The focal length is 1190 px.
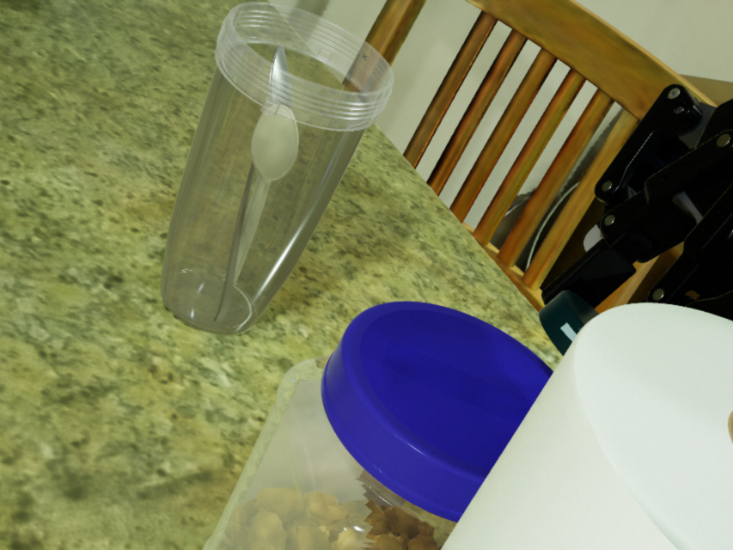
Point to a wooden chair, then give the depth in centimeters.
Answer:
[589,48], 139.9 centimeters

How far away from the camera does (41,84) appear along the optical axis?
2.999 ft

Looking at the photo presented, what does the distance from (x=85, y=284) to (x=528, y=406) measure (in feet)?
1.13

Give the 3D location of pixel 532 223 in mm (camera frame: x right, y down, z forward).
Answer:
(205, -63, 1464)

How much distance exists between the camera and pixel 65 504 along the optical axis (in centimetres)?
59.2

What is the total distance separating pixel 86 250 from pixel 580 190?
0.79m

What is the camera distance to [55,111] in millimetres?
890

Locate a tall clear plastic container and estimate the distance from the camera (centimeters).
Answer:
(217, 247), 69.9 centimeters

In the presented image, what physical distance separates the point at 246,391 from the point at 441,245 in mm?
291

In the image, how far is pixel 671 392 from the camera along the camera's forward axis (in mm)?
331

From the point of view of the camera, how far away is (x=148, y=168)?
0.88 m

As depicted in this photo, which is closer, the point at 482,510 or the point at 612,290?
the point at 482,510

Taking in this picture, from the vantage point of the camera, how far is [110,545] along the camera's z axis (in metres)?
0.58

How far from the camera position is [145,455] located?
0.64 meters

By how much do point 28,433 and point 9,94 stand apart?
35.1 cm

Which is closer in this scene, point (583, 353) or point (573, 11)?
point (583, 353)

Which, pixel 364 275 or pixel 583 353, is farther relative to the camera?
pixel 364 275

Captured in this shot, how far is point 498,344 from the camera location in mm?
531

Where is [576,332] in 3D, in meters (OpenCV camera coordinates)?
(0.083, 0.023, 0.471)
